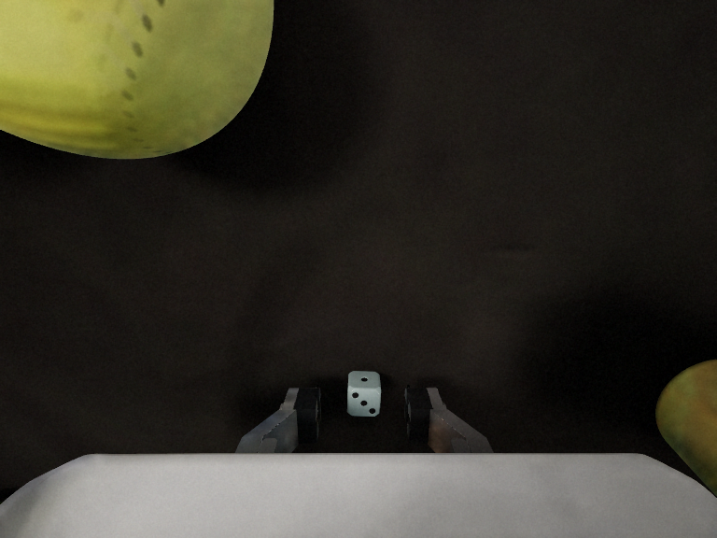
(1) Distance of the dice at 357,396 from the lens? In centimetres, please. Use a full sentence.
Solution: In this image, the depth of the dice at 357,396 is roughly 15.3 cm.
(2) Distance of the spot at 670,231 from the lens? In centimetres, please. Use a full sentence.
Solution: In this image, the depth of the spot at 670,231 is roughly 14.8 cm.
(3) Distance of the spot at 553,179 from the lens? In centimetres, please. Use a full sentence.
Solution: In this image, the depth of the spot at 553,179 is roughly 14.2 cm.
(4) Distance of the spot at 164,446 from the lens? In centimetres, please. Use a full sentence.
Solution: In this image, the depth of the spot at 164,446 is roughly 18.1 cm.
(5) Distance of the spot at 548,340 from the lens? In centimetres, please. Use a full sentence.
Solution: In this image, the depth of the spot at 548,340 is roughly 16.3 cm.
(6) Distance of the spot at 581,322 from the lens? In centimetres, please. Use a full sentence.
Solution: In this image, the depth of the spot at 581,322 is roughly 16.0 cm.
